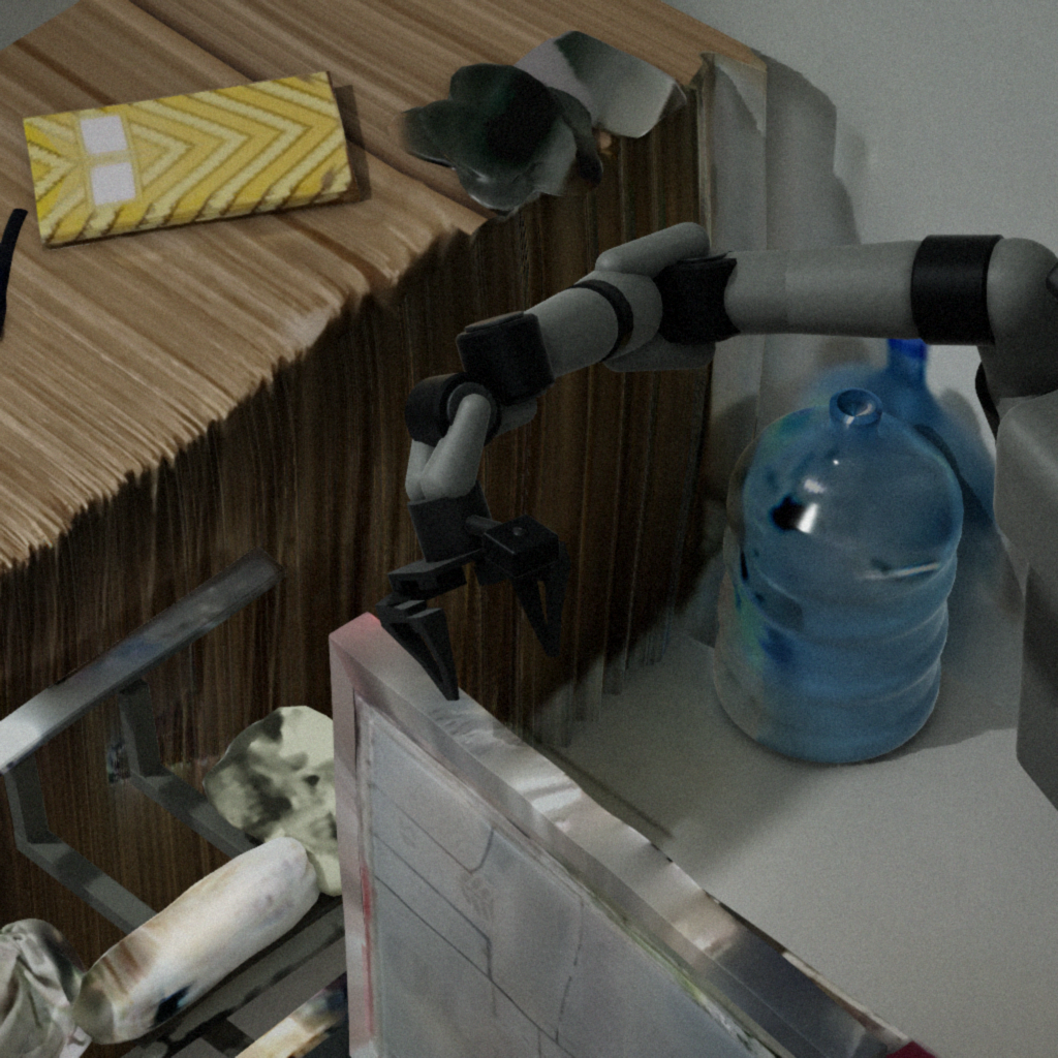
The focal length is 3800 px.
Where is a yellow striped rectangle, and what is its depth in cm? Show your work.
Pixel: (266, 139)
Edge pixels: (33, 184), (344, 135)
Apparent span = sqrt((344 - 33)^2 + (184 - 135)^2) = 315 px
Actual span ≈ 33.2 cm
Distance = focal length * actual span / apparent span = 3800 * 33.2 / 315 = 400.5 cm
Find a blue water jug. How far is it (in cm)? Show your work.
Pixel: (835, 668)
Edge pixels: (724, 563), (952, 586)
Apparent span = sqrt((952 - 724)^2 + (586 - 563)^2) = 229 px
Actual span ≈ 26.6 cm
Distance = focal length * actual span / apparent span = 3800 * 26.6 / 229 = 441.4 cm
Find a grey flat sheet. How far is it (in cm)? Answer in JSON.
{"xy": [603, 76], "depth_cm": 410.5}
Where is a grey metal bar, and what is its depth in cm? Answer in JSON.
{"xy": [73, 704], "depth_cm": 340.0}
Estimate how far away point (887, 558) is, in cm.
429.0
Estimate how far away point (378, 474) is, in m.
4.07
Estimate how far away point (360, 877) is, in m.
3.05
